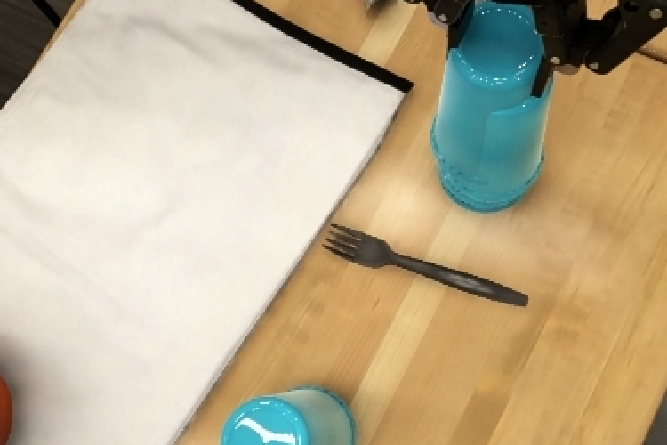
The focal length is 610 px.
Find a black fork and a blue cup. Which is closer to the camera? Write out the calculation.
Black fork: pixel (377, 258), depth ≈ 48.2 cm
Blue cup: pixel (493, 63), depth ≈ 32.5 cm
Depths: 32.5 < 48.2
Answer: blue cup
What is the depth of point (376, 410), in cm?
46.3
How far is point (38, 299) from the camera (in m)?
0.50
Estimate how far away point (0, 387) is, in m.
0.47
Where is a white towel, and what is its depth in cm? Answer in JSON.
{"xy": [128, 137], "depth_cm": 51.9}
